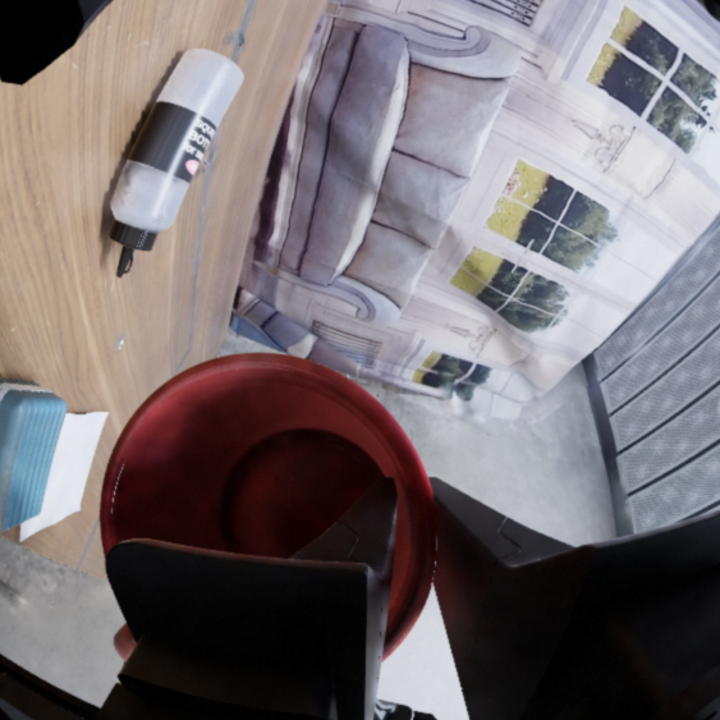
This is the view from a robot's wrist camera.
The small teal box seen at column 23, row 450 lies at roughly 0.195 meters from the camera.
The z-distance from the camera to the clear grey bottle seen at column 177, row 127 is 0.243 meters.
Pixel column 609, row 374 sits 1.567 meters from the camera.
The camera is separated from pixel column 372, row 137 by 0.604 meters.
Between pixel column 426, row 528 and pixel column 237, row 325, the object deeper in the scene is pixel column 237, row 325.
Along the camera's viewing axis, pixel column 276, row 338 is 1.017 meters out.
